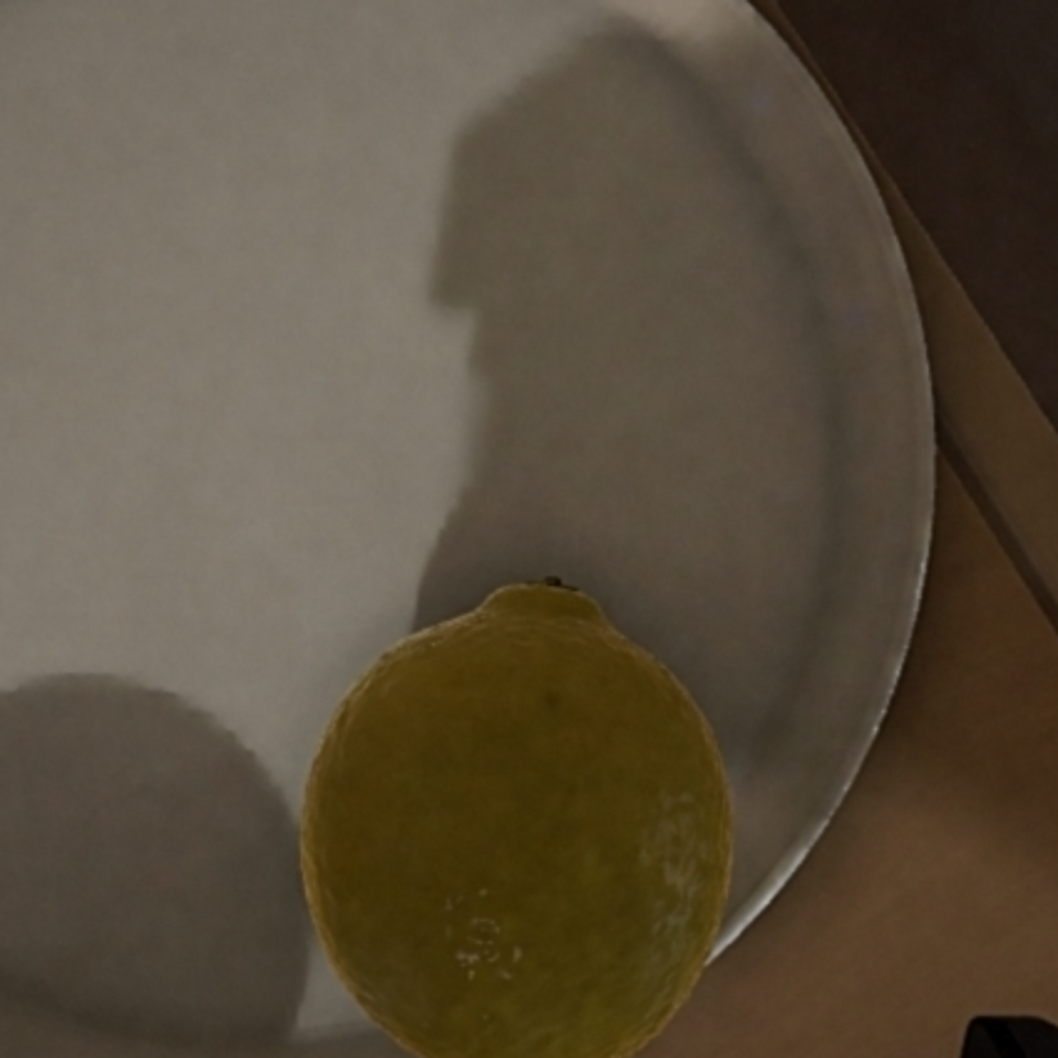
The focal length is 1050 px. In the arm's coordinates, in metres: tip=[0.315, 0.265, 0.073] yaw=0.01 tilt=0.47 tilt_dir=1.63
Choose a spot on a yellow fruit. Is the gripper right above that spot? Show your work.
Yellow fruit: at (557, 890)
Going straight down, the gripper lands at: (475, 899)
Gap right in the picture ≈ 0.011 m
Gap up in the picture ≈ 0.002 m
Picture right, in the arm's axes = (cos(yaw), sin(yaw)) = (cos(0.01), sin(0.01)) = (1.000, 0.010)
Picture up, in the arm's axes = (-sin(yaw), cos(yaw)) = (-0.010, 1.000)
Move = gap right × picture right + gap up × picture up = 0.011 × (1.000, 0.010) + 0.002 × (-0.010, 1.000) = (0.011, 0.002) m
Target = tip + move = (0.315, 0.265) + (0.011, 0.002) = (0.326, 0.267) m
Distance to move = √(0.011² + 0.002²) = 0.011 m
Lined up (within 0.02 m)? 0.011 < 0.02, so yes
